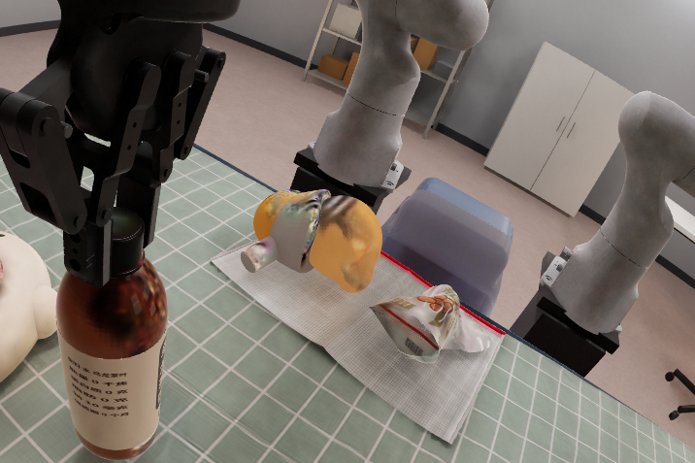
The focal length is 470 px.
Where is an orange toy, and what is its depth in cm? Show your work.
Location: (314, 232)
Endpoints: (253, 223), (381, 250)
Apparent span = sqrt((381 - 253)**2 + (250 - 223)**2) = 131 px
Physical span ~ 15.5 cm
Depth = focal length * physical span / apparent span = 470 * 15.5 / 131 = 55.6 cm
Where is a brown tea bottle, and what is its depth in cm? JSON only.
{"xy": [124, 310], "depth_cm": 21.8}
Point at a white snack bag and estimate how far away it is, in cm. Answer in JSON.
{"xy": [413, 333], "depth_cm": 47.6}
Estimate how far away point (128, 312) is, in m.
0.219
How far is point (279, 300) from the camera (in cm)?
54.1
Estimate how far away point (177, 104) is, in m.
0.189
